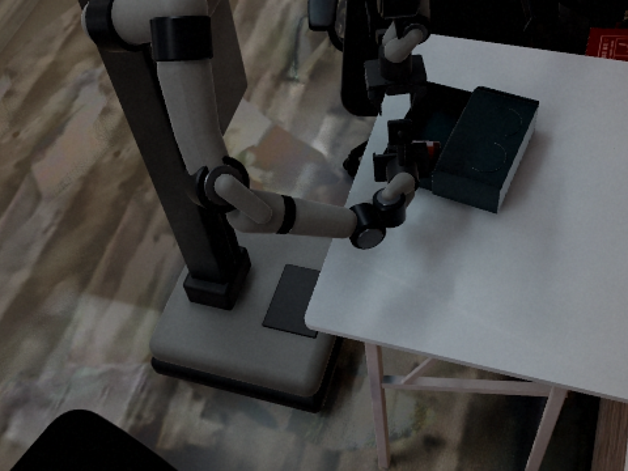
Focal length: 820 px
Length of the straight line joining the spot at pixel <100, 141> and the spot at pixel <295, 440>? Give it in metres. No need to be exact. About 1.3m.
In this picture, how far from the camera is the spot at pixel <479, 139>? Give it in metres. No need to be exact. About 1.6m.
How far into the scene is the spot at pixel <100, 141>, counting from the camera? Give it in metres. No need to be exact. About 2.9m.
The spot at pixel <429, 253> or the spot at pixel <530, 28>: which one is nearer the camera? The spot at pixel <429, 253>.
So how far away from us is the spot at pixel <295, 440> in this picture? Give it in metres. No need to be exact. About 2.2m.
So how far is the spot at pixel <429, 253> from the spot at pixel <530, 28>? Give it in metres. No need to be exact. About 1.0m.
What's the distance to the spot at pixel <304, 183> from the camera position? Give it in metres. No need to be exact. About 2.7m.
